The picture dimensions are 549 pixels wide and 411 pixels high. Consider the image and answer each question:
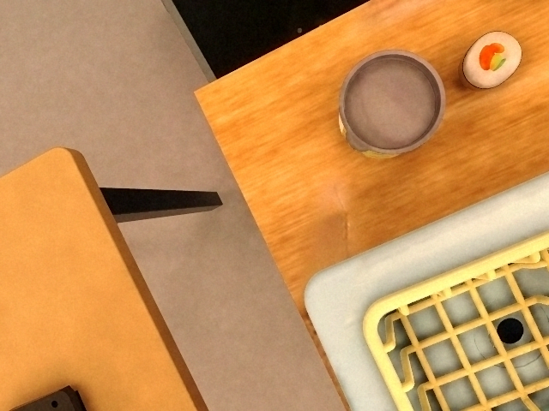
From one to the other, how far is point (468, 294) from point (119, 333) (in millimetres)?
291

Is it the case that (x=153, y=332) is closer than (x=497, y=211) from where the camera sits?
No

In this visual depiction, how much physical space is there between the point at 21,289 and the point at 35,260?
0.031 m

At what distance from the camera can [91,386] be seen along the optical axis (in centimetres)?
40.1

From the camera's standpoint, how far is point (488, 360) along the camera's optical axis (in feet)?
0.977

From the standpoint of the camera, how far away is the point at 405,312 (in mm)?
252

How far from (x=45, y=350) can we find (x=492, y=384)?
37.1 centimetres

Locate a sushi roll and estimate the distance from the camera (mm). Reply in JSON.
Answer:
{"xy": [479, 68], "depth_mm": 298}

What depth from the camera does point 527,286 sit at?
300mm

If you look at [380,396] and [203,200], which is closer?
[380,396]

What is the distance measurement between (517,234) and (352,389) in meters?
0.129

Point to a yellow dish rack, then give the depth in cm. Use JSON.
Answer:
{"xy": [481, 268], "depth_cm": 24.3}

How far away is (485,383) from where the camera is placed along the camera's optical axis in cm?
30.4

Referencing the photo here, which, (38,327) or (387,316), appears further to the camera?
(38,327)

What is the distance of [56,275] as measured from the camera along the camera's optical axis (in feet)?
1.319

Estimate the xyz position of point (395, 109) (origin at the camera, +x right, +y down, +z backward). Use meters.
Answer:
(0.079, -0.063, -0.290)

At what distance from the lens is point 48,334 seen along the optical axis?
404 millimetres

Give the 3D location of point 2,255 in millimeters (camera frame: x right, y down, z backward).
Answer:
(-249, 46, -408)

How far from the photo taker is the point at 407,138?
0.951ft
